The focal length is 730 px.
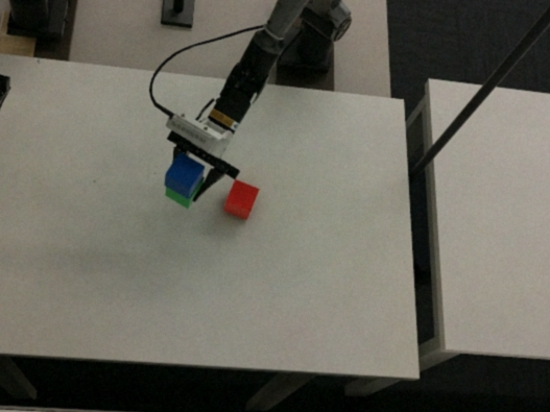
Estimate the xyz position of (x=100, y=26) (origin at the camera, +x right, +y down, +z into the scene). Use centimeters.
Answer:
(-37.8, -38.9, 157.1)

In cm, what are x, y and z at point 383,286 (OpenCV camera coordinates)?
(21.0, 15.6, 141.7)

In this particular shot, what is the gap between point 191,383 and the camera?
78.75 inches

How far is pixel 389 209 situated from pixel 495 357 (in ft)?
3.080

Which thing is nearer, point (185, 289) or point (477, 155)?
point (185, 289)

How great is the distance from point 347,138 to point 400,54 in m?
1.136

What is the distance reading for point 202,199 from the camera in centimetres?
141.7

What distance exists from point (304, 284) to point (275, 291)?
0.194ft

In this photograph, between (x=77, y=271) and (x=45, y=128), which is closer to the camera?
(x=77, y=271)

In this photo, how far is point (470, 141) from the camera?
5.178 ft

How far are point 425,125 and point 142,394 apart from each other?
103.3cm

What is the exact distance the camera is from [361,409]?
206.0 cm

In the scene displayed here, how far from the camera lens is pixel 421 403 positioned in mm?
2098

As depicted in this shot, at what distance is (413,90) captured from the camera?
98.87 inches

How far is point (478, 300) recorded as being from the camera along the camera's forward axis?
4.727 ft

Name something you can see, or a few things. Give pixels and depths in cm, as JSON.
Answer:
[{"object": "red cube", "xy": [243, 198], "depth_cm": 137.9}, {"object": "green cube", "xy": [186, 204], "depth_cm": 131.9}, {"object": "blue cube", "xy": [185, 167], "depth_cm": 125.3}]

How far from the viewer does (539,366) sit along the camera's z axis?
7.242ft

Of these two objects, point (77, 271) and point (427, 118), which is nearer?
point (77, 271)
